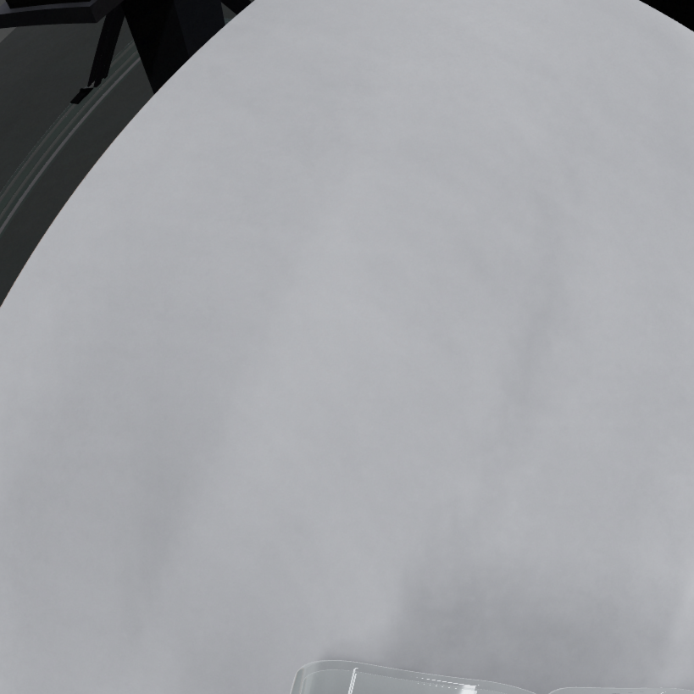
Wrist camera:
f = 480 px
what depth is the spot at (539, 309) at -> 13.0 cm
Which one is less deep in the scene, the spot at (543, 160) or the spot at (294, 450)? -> the spot at (294, 450)
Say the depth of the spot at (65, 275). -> 13.0 cm
